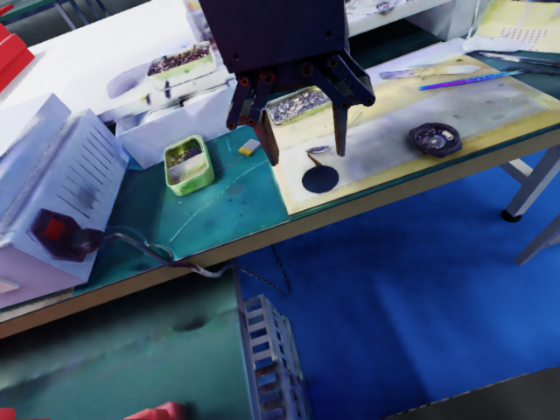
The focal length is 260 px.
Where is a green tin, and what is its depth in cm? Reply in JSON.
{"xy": [179, 173], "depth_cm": 37.2}
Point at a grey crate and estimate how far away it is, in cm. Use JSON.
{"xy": [290, 356], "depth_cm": 79.8}
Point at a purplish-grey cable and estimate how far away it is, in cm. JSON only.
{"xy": [128, 238], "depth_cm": 28.4}
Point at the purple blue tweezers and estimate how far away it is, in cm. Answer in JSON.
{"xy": [486, 76], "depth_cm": 34.2}
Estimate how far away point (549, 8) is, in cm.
37.0
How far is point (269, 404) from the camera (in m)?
0.577
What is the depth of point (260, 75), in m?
0.195
